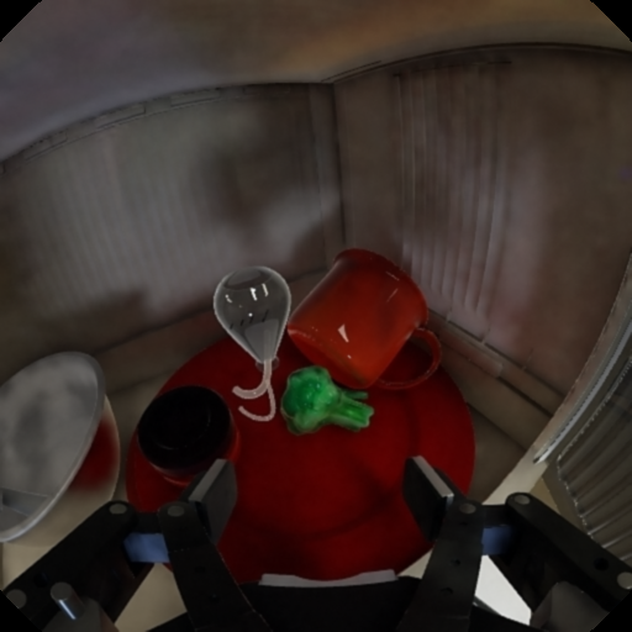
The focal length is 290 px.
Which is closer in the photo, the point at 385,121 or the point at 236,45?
the point at 236,45

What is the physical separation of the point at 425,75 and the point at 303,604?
0.842ft

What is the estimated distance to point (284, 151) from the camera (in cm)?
23.7

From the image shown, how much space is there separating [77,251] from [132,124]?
0.115m

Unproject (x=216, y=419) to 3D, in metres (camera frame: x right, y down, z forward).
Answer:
(-0.060, 0.062, 0.158)

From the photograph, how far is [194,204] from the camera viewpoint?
0.221 meters

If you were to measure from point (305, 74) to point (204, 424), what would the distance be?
0.278m

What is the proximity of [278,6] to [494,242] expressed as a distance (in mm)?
176

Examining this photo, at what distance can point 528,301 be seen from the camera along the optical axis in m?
0.145

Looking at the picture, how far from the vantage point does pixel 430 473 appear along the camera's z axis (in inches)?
3.62

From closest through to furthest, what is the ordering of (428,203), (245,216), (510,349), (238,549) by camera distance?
(238,549)
(510,349)
(428,203)
(245,216)

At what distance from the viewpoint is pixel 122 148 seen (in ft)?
0.549

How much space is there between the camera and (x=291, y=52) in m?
0.127

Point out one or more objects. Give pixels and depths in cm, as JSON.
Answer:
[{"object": "clear teardrop-shaped container", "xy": [246, 301], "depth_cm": 19.9}, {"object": "dark round lid", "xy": [182, 419], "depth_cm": 16.6}, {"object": "red mug", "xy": [357, 321], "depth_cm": 17.6}, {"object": "toy broccoli", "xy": [309, 411], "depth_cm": 17.1}]

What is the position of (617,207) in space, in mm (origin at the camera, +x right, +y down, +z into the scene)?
(145, -52, 76)

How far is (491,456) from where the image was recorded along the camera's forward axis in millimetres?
165

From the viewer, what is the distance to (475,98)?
12.0 centimetres

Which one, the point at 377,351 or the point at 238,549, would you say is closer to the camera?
the point at 238,549
